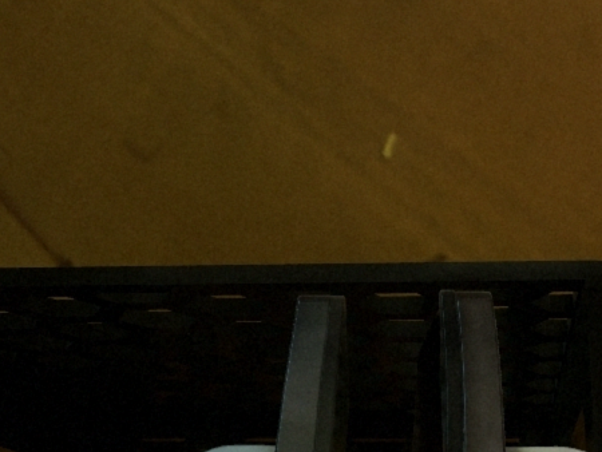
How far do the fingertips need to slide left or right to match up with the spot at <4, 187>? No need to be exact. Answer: left: 0.13 meters
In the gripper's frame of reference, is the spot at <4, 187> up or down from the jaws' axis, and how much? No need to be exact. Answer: down: 0.08 meters
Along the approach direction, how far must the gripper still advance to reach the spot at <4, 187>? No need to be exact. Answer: 0.17 meters
